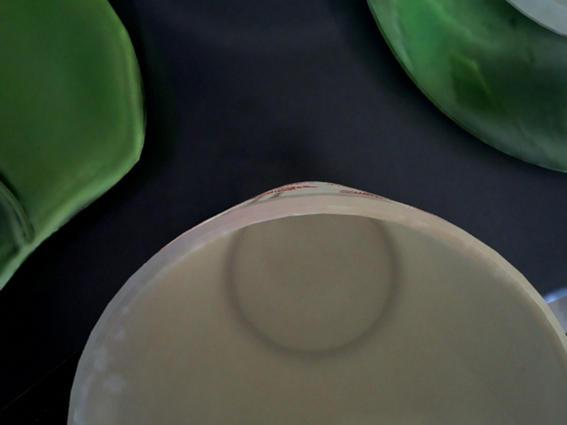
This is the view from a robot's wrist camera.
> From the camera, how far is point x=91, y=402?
~6.5 cm
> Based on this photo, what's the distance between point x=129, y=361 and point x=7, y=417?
~2.1 cm
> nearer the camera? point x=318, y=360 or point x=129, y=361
Point x=129, y=361
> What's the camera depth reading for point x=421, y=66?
~13.0 cm
